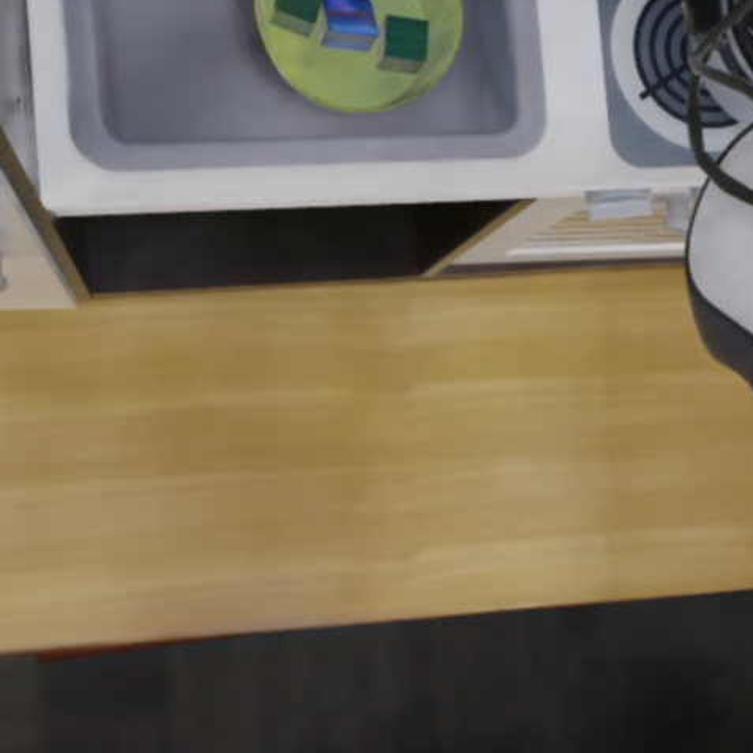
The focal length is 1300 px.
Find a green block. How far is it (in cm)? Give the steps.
Position in the image: (395, 44)
Endpoints: (398, 72), (406, 17)
Size in the image = sqrt((406 - 398)^2 + (72 - 17)^2) = 56 px
Real size ≈ 3.3 cm
Depth = focal length * real size / size in the image = 1300 * 3.3 / 56 = 76.6 cm
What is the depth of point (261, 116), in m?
0.763
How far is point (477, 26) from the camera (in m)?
0.790
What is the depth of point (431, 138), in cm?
71.0
